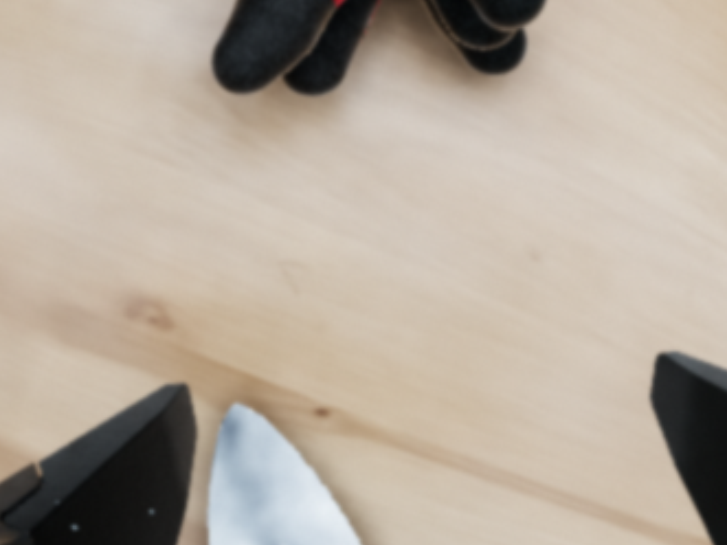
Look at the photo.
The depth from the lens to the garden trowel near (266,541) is 18 cm.
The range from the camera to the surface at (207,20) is 18 cm.
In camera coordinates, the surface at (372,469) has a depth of 19 cm.
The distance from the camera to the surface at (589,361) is 19 cm.
